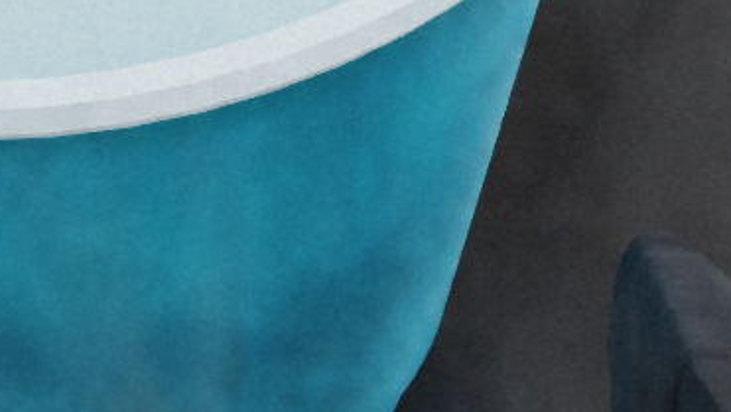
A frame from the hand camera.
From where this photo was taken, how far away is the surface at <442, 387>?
roughly 21.5 cm
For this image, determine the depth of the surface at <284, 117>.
roughly 10.6 cm
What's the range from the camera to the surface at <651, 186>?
roughly 23.2 cm
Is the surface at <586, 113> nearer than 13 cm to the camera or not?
no
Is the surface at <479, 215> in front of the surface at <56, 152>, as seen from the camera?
no
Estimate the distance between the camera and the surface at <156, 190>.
roughly 10.8 cm
